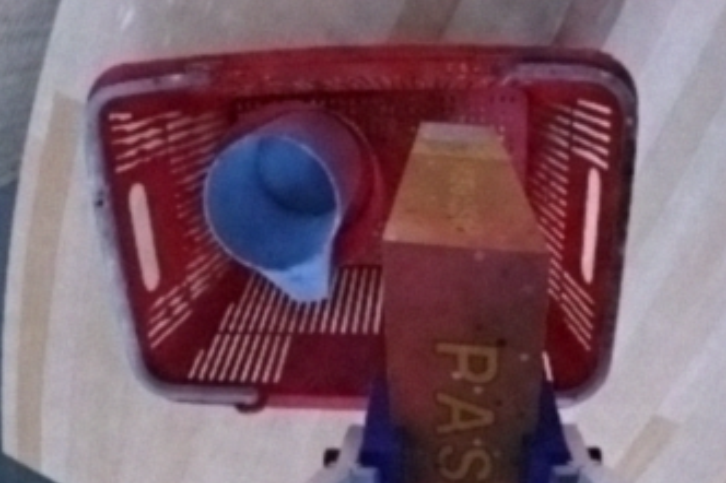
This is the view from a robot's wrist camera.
- How deep is the red basket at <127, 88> relative to the fingertips, in the gripper's pointing direction? Roughly is fine. Tell me briefly.
- About 5in.
- What is the distance between the camera and the blue cup at <285, 221>? Roughly is fine. Tell me briefly.
- About 16in.
- The gripper must shift which way to line up with the blue cup at <285, 221>, left or right? Tell me briefly.
- Looks like left.
- Would the gripper have to move left or right to meet the red basket? Answer in a sentence.
- Pretty sure it's left.
